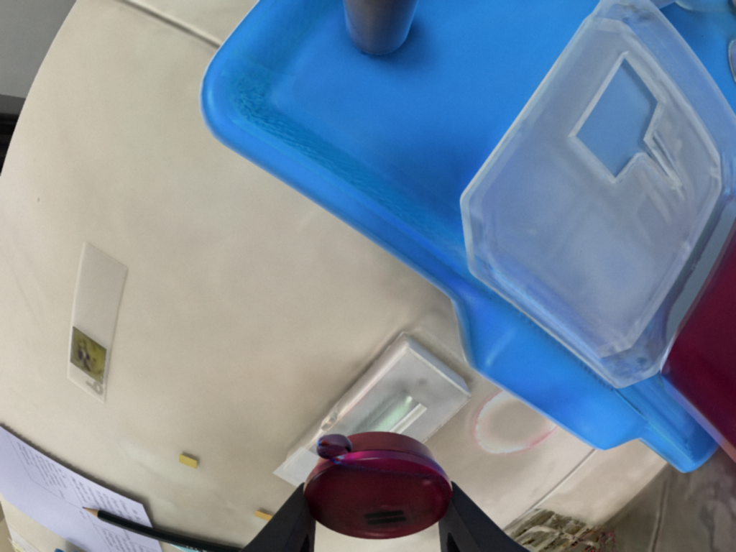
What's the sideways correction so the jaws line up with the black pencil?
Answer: Left: 4.9 inches
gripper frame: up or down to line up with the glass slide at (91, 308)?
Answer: Up
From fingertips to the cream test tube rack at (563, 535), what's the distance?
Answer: ~5.7 inches
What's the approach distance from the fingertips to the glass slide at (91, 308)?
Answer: ~1.7 inches
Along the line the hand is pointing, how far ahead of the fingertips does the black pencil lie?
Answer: ~1.5 inches
